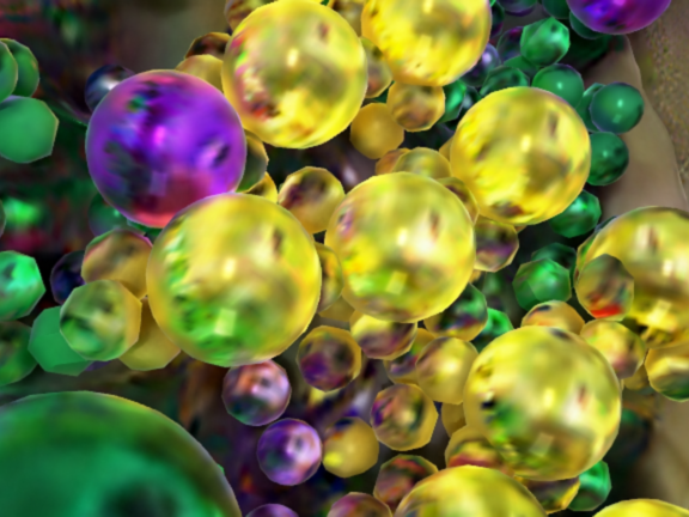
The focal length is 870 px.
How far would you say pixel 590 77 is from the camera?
0.263 metres

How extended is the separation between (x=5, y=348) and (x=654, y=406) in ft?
0.463

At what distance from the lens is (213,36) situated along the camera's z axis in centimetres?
19.2

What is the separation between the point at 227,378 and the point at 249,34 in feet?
0.219

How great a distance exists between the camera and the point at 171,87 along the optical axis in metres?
0.153

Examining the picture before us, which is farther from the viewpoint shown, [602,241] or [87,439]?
[602,241]

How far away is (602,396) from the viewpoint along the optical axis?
0.514 feet

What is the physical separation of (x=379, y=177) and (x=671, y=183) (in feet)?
0.389

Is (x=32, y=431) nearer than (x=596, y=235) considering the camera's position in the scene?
Yes

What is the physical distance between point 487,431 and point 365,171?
0.255ft

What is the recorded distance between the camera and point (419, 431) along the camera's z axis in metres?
0.172

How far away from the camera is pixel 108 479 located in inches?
4.01

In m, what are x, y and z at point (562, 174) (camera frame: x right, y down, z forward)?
(0.044, -0.017, 0.176)

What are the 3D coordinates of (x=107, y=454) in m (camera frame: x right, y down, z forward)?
(-0.029, 0.024, 0.105)

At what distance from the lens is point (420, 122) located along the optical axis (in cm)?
20.0

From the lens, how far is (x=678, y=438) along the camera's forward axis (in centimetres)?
19.8

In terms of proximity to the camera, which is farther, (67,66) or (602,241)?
(67,66)
